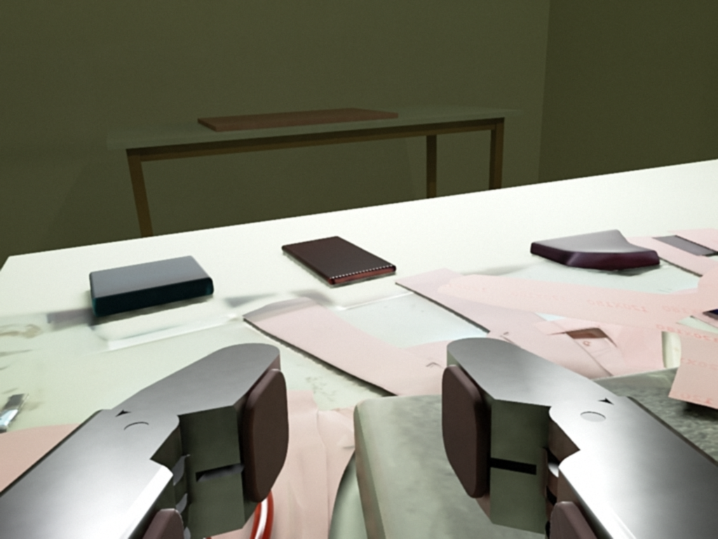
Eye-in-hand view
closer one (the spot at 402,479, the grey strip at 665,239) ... spot at 402,479
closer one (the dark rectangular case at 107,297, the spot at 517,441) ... spot at 517,441
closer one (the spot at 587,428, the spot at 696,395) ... spot at 587,428
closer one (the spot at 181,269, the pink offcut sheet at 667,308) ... pink offcut sheet at 667,308
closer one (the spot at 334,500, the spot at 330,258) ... spot at 334,500
